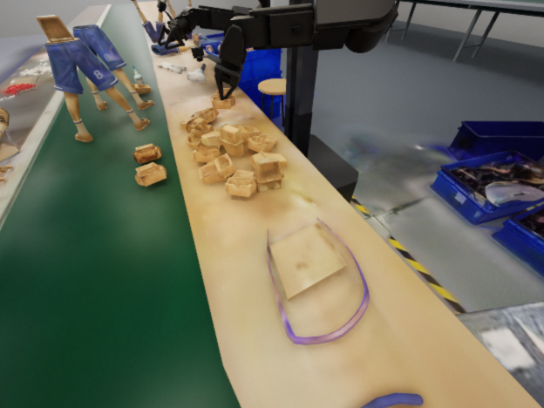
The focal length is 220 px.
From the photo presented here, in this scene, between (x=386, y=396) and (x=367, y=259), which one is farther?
(x=367, y=259)

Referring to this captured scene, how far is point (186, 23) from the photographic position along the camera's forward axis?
93.9cm

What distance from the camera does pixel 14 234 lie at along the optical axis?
47.9 centimetres

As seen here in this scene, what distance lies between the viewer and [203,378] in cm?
30.5

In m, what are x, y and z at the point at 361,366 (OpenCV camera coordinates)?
(0.120, 0.220, 0.304)

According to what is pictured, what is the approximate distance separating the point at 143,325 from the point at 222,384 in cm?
15.4

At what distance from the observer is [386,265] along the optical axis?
40.6 cm

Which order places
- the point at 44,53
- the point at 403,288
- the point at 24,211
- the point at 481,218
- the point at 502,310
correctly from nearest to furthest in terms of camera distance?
the point at 403,288, the point at 24,211, the point at 502,310, the point at 481,218, the point at 44,53

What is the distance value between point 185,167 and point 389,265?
1.760ft

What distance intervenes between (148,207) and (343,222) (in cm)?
44.7

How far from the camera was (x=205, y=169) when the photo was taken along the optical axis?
581 mm

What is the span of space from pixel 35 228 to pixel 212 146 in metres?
0.45

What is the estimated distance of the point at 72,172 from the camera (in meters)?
0.62

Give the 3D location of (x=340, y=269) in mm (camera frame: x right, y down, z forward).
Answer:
(118, 114, 388)

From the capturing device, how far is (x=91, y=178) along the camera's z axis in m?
0.60

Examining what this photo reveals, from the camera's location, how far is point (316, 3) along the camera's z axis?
1.599 ft

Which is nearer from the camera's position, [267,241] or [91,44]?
[267,241]
